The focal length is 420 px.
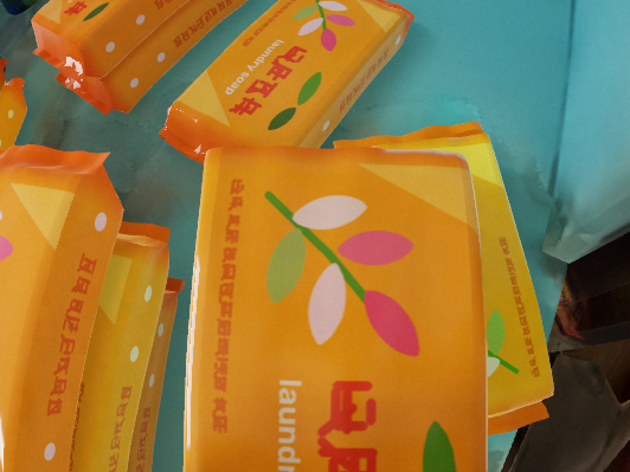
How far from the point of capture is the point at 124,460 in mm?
119

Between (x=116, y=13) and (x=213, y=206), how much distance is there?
14.3 cm

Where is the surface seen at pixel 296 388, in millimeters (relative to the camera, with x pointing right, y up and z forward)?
(-4, -29, 76)

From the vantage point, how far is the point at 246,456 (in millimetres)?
71

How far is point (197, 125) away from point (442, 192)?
121 mm

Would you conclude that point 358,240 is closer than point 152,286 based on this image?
Yes

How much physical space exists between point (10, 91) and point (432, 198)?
25.3 cm

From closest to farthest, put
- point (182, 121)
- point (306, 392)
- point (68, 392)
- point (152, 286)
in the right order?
point (306, 392), point (68, 392), point (152, 286), point (182, 121)

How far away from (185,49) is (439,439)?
228mm

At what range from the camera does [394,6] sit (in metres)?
0.195

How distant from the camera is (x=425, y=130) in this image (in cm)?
17.0

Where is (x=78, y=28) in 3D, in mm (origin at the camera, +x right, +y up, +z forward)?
(-113, 98, 158)

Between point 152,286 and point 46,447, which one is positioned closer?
point 46,447

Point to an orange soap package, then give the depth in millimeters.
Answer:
(328, 354), 77 millimeters

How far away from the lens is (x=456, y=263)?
0.081 meters

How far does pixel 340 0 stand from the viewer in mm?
190

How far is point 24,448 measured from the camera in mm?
78

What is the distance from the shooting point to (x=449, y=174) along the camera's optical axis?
88 millimetres
